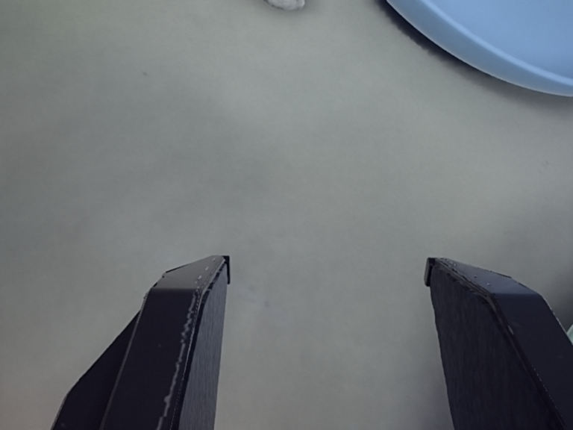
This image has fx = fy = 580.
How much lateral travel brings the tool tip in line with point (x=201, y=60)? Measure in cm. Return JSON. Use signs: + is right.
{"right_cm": -3.5}
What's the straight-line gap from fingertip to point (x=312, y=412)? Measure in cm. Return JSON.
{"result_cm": 6.5}
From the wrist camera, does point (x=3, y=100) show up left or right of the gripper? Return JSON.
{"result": "left"}
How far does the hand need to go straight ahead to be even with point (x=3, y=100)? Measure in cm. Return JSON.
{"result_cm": 6.5}
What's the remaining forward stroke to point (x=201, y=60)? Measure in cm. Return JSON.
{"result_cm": 9.6}
